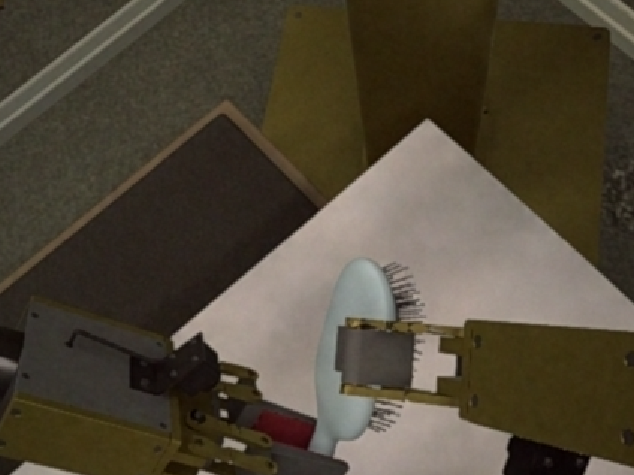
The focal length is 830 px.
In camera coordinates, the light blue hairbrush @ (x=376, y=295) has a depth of 0.467 m.
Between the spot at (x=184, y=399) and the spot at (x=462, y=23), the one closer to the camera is the spot at (x=184, y=399).
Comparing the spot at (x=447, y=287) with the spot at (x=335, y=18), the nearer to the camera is the spot at (x=447, y=287).
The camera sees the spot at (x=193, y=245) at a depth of 1.029 m.
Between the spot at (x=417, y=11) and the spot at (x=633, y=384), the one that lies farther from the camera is the spot at (x=417, y=11).
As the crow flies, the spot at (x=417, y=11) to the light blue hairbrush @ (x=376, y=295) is 0.385 m.
